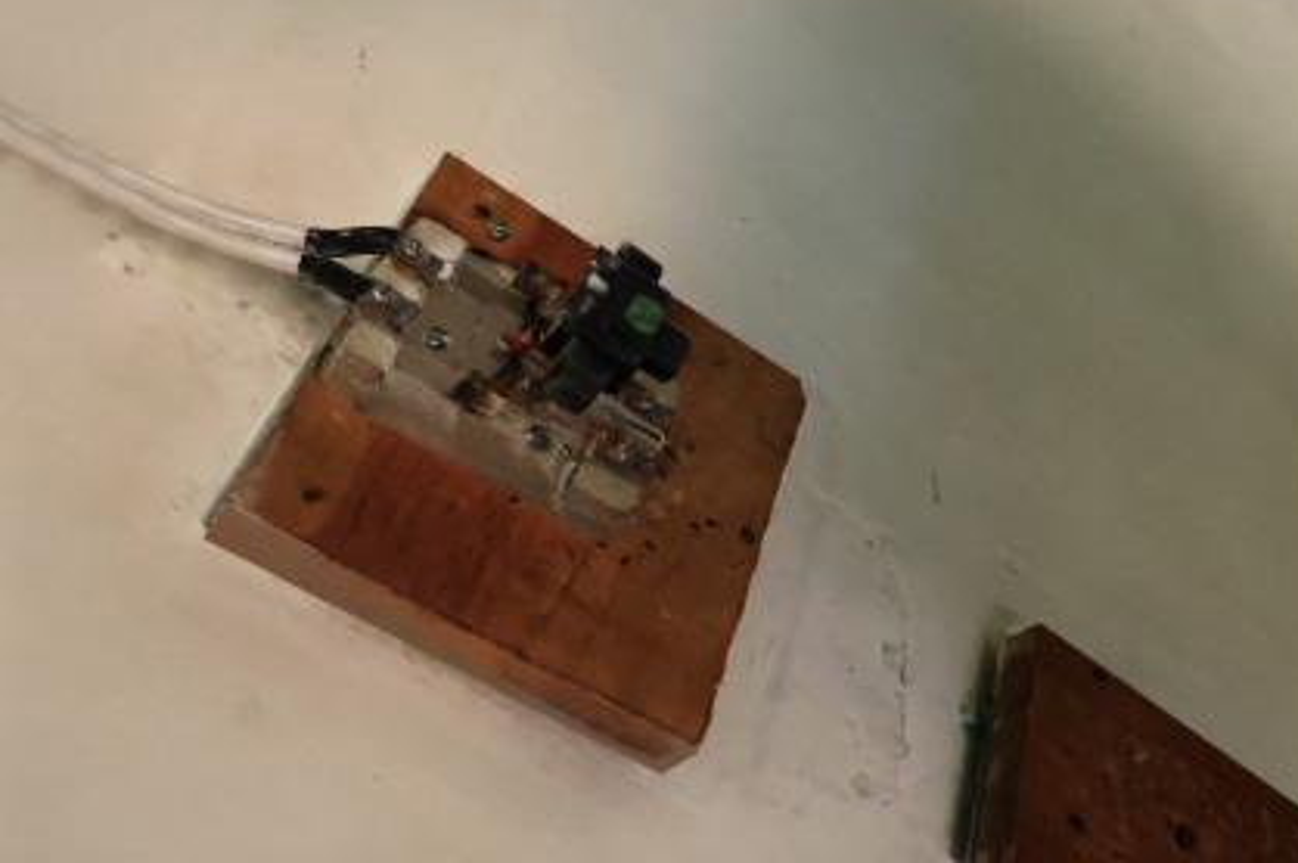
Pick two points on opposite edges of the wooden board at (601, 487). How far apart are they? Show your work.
Real size ≈ 12.7 cm
Edge pixels: (324, 344), (757, 568)
Size in pixels = √((757 - 324)² + (568 - 344)²) = 488 px
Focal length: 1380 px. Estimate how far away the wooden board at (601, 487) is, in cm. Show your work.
Depth = focal length · real size / size in pixels = 1380 · 12.7 / 488 = 35.9 cm
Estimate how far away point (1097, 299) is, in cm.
59.2
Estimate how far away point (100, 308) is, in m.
0.33
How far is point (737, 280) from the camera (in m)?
0.46
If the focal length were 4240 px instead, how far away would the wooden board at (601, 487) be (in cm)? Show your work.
Depth = focal length · real size / size in pixels = 4240 · 12.7 / 488 = 110.3 cm
